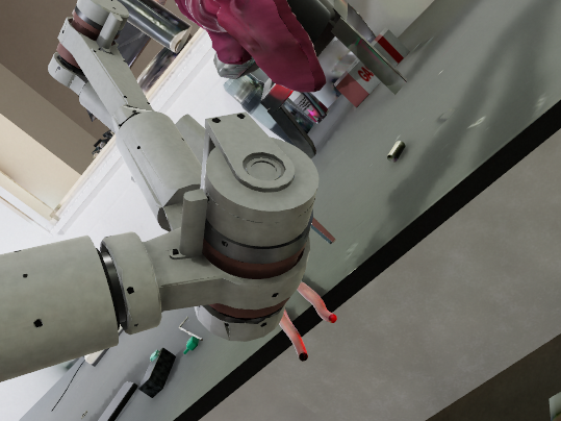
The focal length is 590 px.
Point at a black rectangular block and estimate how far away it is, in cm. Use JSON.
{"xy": [152, 389], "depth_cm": 89.3}
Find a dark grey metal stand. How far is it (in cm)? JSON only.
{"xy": [363, 51], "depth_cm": 97.2}
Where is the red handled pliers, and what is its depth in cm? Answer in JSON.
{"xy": [305, 289], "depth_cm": 66.6}
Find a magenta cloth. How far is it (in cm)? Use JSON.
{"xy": [230, 15], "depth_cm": 85.3}
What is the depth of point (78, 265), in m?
0.311
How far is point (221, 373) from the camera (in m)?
0.738
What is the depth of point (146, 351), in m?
1.160
